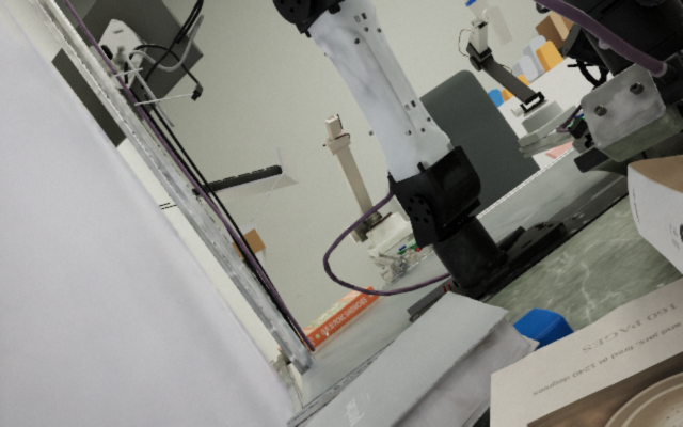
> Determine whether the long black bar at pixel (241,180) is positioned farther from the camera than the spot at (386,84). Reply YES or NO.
YES
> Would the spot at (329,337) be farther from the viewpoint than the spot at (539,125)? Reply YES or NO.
NO
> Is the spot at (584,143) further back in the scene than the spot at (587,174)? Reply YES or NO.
NO
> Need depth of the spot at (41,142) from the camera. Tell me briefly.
50.1 cm.
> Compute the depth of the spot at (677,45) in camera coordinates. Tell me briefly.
Approximately 35.3 cm.
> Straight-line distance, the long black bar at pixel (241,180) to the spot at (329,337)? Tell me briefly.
About 32.6 cm.
